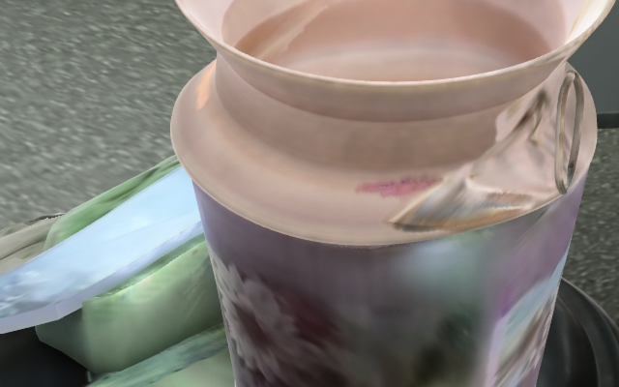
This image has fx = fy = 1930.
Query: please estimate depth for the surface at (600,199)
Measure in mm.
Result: 1797 mm from the camera.
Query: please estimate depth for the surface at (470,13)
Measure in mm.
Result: 828 mm from the camera.
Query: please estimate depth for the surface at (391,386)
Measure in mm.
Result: 770 mm from the camera.
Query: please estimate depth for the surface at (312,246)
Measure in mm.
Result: 727 mm from the camera.
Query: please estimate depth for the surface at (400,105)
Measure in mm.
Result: 687 mm from the camera.
